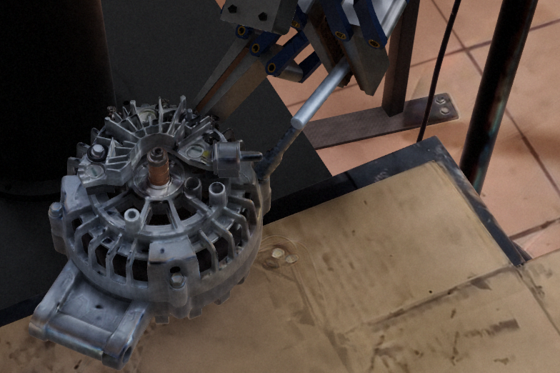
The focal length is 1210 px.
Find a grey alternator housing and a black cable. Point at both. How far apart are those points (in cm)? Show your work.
Grey alternator housing: at (198, 215), depth ~ 74.1 cm
Black cable: at (431, 93), depth ~ 136.0 cm
Gap in the image plane ~ 20.8 cm
Depth gap = 136.0 - 74.1 = 61.9 cm
Straight-line distance = sqrt(gap in the image plane**2 + depth gap**2) = sqrt(20.8**2 + 61.9**2) = 65.3 cm
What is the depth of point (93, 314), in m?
0.745
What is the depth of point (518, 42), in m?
1.107
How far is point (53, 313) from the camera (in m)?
0.739
